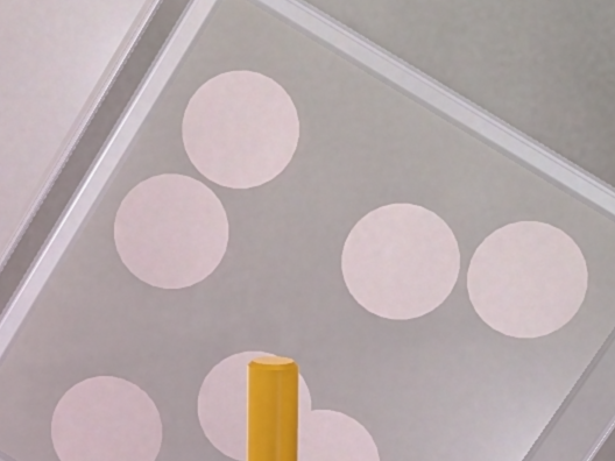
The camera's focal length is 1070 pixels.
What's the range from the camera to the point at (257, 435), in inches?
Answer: 3.9 inches
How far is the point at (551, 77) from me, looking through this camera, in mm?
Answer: 170 millimeters
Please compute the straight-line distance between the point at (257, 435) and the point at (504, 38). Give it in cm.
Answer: 9.1 centimeters
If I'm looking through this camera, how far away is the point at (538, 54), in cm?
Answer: 17.0 centimeters
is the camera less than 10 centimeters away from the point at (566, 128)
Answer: No
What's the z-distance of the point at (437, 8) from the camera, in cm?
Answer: 16.9 centimeters
